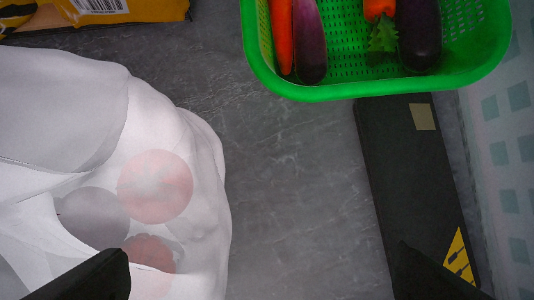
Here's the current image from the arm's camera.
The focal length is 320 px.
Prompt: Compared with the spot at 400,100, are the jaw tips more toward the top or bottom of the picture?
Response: Bottom.

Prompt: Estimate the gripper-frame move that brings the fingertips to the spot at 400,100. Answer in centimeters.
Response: Right: 16.1 centimetres, down: 3.8 centimetres, forward: 29.6 centimetres.

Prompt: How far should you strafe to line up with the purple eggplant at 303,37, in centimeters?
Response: Right: 4.4 centimetres.

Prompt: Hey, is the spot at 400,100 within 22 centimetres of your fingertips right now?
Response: No.

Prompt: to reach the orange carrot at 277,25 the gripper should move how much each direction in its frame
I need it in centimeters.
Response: Right: 1.5 centimetres, up: 4.2 centimetres, forward: 33.9 centimetres.

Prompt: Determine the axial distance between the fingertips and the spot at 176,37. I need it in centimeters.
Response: Roughly 35.9 centimetres.

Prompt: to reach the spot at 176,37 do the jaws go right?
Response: No.

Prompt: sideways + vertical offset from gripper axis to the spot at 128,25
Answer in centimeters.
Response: Left: 17.2 centimetres, up: 4.1 centimetres.

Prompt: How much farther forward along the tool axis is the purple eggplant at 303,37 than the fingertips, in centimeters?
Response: Roughly 31.8 centimetres.

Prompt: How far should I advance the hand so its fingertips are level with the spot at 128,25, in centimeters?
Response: Roughly 35.8 centimetres.

